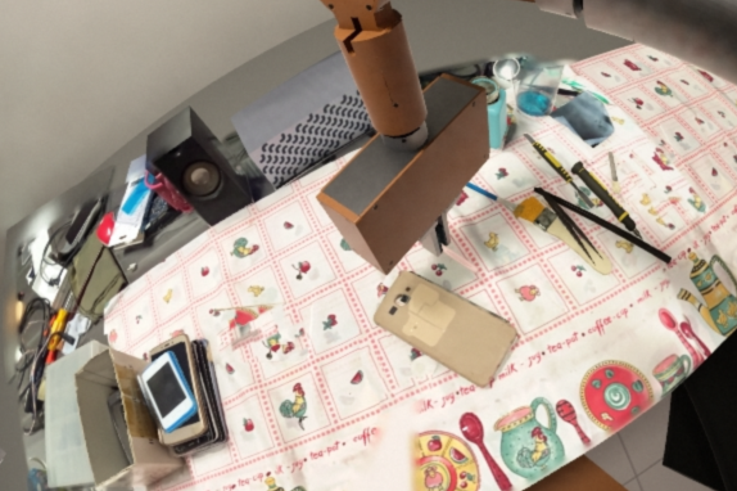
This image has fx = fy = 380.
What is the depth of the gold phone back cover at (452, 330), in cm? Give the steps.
Actual size ≈ 15.7 cm
Endpoints: (387, 291), (503, 361)
Size in pixels = sqrt((503 - 387)^2 + (361 - 291)^2) = 135 px
Distance = focal length * actual size / size in pixels = 380 * 15.7 / 135 = 44.2 cm
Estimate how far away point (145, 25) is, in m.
0.733
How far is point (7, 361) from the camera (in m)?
0.694
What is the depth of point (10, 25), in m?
0.523
